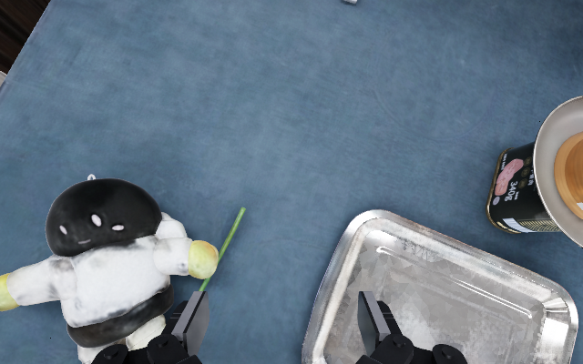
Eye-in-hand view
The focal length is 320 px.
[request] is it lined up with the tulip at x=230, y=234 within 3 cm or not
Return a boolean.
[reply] False
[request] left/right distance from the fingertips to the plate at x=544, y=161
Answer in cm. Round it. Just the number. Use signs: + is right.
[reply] 22
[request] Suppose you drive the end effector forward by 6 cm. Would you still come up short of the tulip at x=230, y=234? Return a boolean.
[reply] True
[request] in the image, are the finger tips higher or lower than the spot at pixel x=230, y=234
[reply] Lower
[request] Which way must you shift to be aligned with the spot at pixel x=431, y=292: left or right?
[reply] right
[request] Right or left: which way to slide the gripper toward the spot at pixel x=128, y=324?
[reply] left
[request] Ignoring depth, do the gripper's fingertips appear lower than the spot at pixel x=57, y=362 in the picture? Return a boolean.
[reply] False
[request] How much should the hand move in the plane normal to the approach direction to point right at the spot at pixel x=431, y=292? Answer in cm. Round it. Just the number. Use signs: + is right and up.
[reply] [15, -8]
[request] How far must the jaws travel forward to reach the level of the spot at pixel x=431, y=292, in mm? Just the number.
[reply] 132
